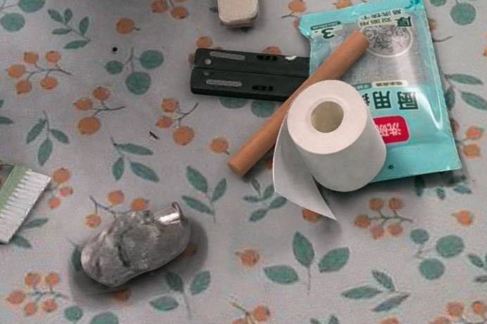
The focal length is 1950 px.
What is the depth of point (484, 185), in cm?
240.6
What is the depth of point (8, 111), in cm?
248.0
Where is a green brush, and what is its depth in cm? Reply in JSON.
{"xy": [17, 203], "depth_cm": 239.7}
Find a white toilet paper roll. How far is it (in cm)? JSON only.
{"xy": [343, 148], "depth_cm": 229.3}
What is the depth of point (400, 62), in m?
2.466
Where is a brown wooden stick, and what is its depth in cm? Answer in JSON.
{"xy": [348, 55], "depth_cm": 244.4}
